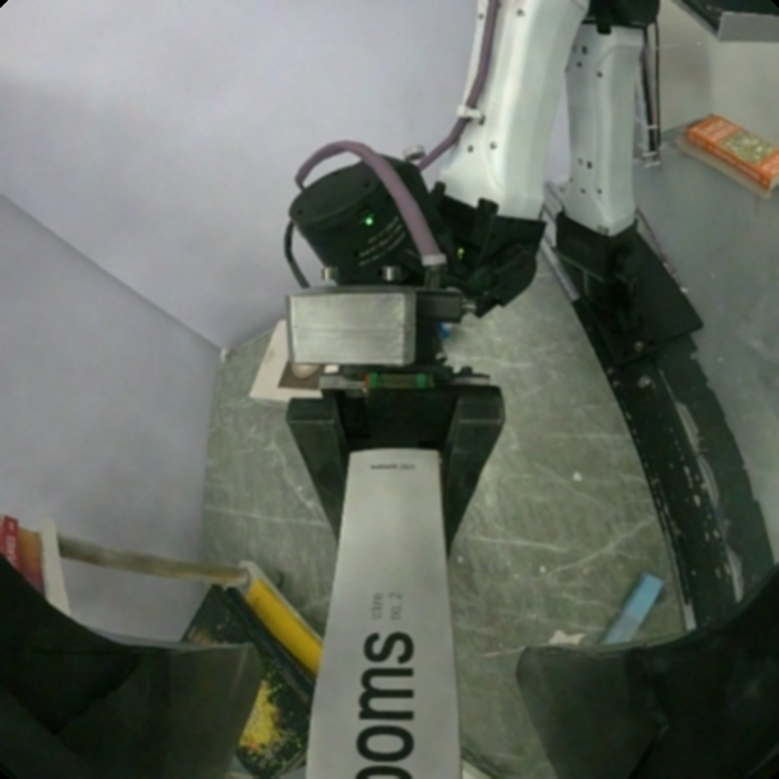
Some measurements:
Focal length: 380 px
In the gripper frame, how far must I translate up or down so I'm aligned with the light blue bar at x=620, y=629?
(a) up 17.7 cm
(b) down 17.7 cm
(b)
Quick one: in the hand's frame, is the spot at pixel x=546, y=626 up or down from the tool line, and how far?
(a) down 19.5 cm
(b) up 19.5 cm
(a)
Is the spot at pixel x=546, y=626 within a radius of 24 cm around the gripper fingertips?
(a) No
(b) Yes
(a)
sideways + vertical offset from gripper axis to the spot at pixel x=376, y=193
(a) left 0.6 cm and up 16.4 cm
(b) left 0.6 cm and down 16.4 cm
(a)
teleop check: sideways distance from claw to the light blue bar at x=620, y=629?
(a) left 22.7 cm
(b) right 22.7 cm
(b)
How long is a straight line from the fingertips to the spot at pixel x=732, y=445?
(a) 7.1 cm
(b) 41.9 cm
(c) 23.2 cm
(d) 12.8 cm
(b)
